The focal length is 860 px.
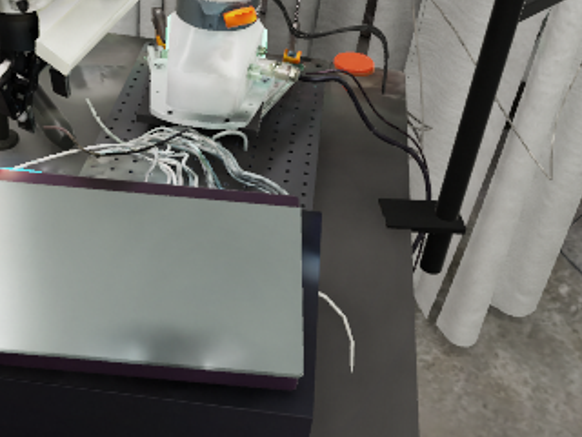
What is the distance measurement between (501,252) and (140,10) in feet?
3.20

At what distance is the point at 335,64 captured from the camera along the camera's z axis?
1458 mm

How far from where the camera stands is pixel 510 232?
76.57 inches

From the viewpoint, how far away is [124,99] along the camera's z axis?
127.3cm

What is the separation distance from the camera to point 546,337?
2251 millimetres

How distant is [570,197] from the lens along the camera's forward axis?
2.06m

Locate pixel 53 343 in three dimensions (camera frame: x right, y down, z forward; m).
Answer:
(-0.194, 0.102, 0.690)

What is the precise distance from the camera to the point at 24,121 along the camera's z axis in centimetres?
94.8

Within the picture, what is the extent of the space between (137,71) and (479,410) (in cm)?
117.6

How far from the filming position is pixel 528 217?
6.933 feet

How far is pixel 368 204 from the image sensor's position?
1.15 meters

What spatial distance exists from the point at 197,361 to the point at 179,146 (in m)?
0.52

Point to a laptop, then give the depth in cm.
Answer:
(239, 325), 73.4 cm

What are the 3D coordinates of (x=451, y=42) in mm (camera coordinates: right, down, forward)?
(351, -384, 1915)

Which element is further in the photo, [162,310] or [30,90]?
[30,90]

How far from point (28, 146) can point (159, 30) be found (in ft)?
1.25
